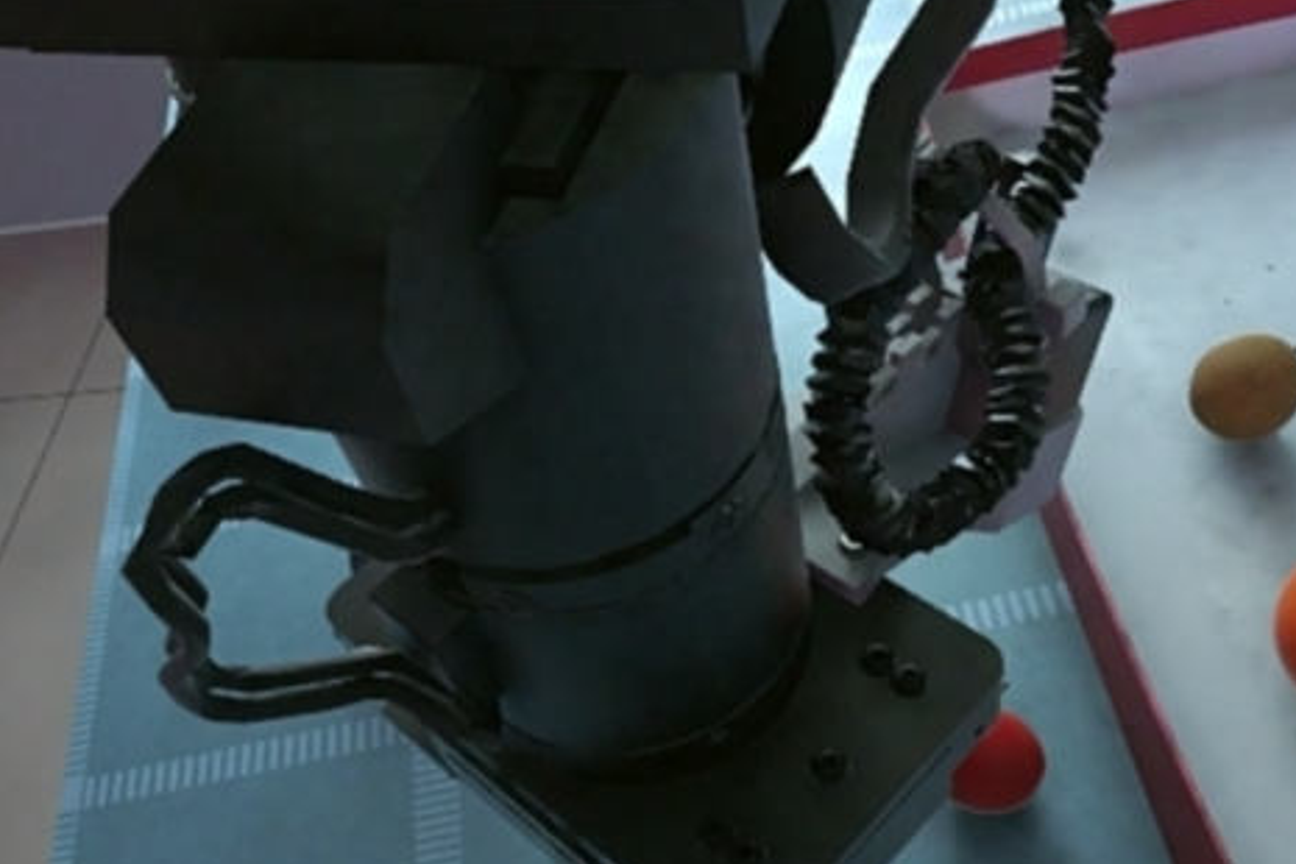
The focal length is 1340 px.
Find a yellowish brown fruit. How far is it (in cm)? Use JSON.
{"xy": [1261, 391], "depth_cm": 34.4}
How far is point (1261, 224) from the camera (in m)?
0.414
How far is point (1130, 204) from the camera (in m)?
0.430
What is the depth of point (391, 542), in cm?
14.5
